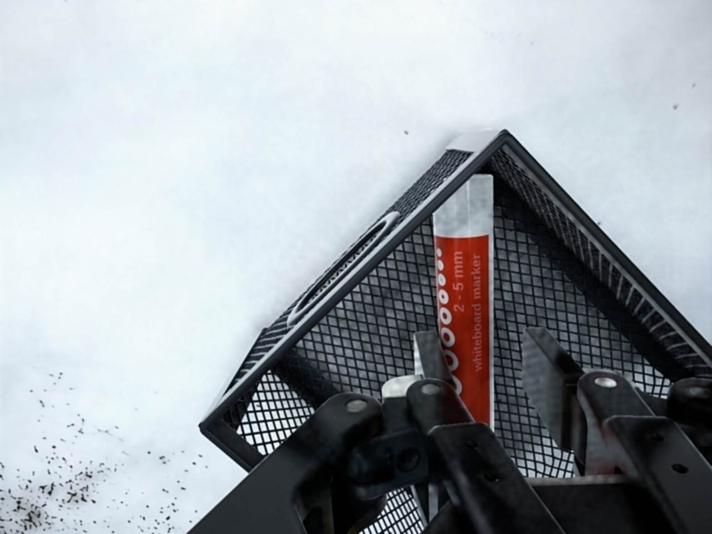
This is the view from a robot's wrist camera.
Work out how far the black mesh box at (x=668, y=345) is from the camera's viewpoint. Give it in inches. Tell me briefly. The black mesh box at (x=668, y=345) lies at roughly 6.2in from the camera.
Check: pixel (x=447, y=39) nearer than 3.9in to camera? no
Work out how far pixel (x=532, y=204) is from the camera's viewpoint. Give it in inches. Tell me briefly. The camera is separated from pixel (x=532, y=204) by 5.9in.
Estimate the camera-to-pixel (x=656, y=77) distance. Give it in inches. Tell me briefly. Pixel (x=656, y=77) has a depth from the camera of 6.1in.
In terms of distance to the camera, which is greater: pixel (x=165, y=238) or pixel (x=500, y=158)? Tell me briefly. Measured from the camera, the farther of pixel (x=165, y=238) and pixel (x=500, y=158) is pixel (x=165, y=238).
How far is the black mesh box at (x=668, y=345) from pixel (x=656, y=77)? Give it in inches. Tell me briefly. The black mesh box at (x=668, y=345) and pixel (x=656, y=77) sit about 3.3in from each other.
